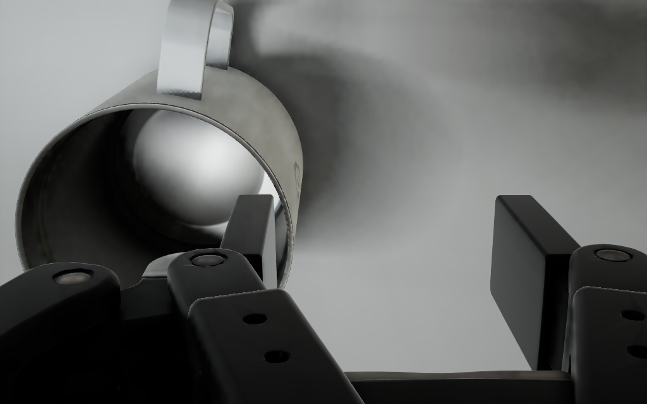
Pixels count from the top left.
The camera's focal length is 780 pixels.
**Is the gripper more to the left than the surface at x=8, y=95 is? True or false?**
False.

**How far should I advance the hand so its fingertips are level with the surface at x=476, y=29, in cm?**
16.3 cm.

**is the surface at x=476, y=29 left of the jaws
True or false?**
False.

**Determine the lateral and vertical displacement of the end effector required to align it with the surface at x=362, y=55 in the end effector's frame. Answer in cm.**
0.3 cm right; 1.9 cm up.

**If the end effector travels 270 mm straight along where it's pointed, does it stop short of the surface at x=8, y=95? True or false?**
False.

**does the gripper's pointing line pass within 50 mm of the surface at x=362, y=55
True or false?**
True.

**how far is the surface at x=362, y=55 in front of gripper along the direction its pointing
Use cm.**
16.3 cm.

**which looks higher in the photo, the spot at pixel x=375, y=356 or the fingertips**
The fingertips.

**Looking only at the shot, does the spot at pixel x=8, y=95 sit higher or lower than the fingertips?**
Higher.

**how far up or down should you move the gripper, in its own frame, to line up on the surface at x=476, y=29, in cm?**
2.9 cm up.

